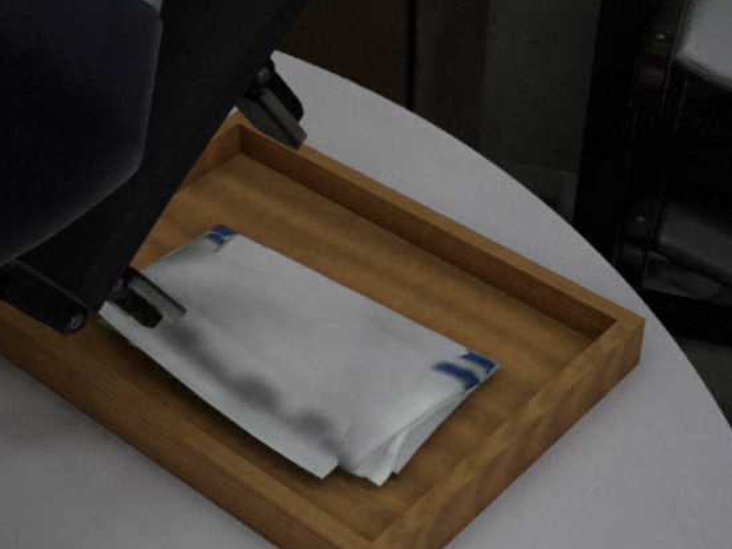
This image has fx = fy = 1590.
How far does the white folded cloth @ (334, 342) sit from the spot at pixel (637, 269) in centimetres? 58.4
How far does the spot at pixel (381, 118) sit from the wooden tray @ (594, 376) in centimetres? 22.3
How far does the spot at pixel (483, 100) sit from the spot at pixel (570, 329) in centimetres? 117.7
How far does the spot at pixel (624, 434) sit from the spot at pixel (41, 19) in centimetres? 44.0
